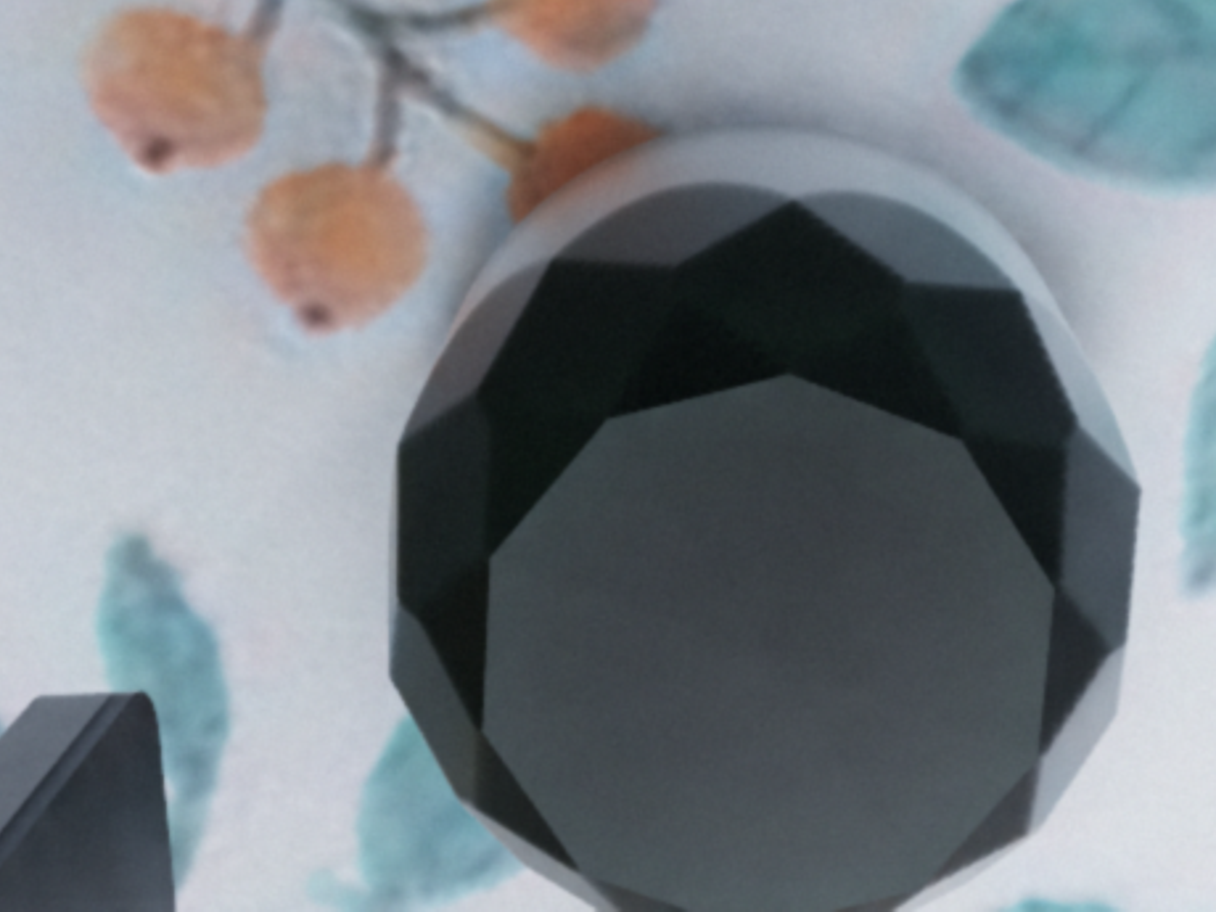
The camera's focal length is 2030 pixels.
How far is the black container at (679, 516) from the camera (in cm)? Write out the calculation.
Real size ~ 6.7 cm
Edge pixels: (389, 516), (1139, 516)
Apparent size = 1139 - 389 = 750 px
Distance from the camera = focal length * real size / apparent size = 2030 * 6.7 / 750 = 18.1 cm
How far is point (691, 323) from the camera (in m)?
0.171
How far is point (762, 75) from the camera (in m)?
0.229
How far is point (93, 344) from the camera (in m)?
0.231
